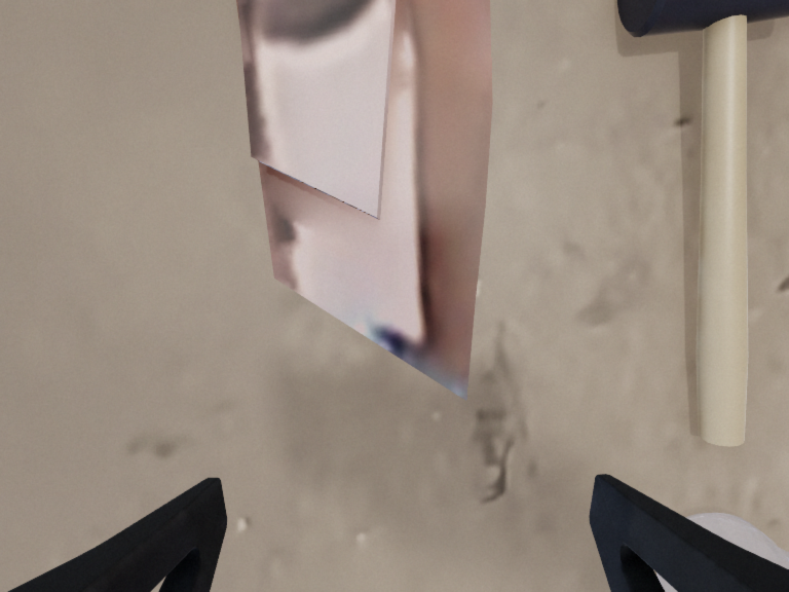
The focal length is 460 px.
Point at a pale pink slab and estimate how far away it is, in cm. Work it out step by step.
Location: (341, 115)
Opposite edges: (246, 109), (388, 109)
Size in pixels = 388 - 246 = 142 px
Real size: about 4.0 cm
Depth = focal length * real size / size in pixels = 460 * 4.0 / 142 = 13.0 cm
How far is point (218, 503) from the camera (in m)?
0.106
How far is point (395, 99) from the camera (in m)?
0.148
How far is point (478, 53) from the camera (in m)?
0.146
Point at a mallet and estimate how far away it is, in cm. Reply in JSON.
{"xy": [718, 230], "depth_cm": 25.8}
